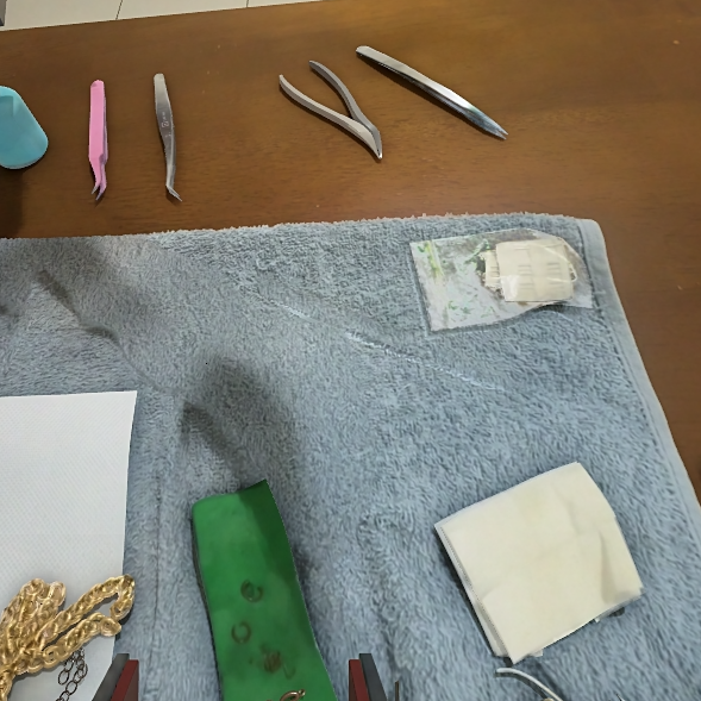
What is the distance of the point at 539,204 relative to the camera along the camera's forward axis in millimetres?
288

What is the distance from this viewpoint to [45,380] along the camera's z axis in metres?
0.23

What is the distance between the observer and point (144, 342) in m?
0.24

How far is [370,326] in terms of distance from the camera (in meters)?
0.25

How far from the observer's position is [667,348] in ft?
0.85

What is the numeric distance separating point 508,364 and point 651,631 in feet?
0.33

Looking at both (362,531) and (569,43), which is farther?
(569,43)

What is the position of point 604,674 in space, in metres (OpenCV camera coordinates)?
(0.081, 0.105, 0.207)

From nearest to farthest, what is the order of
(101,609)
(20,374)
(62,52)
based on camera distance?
(101,609), (20,374), (62,52)

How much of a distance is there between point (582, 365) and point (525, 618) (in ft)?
0.34

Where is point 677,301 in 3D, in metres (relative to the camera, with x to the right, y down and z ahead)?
(0.151, -0.028, 0.268)

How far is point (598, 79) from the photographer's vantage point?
0.33 metres

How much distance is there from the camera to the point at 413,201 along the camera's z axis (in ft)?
0.94

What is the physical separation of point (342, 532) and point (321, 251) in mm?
129

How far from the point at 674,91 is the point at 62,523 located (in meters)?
0.41

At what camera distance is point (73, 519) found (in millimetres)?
207

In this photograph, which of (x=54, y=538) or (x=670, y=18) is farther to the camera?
(x=670, y=18)

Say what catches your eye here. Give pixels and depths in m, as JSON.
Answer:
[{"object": "folded white wipe", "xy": [523, 574], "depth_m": 0.209}, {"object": "thick gold chain", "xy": [13, 640], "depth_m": 0.187}, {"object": "blue bottle", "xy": [7, 145], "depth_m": 0.270}, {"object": "clear plastic packet", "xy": [502, 257], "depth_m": 0.251}]
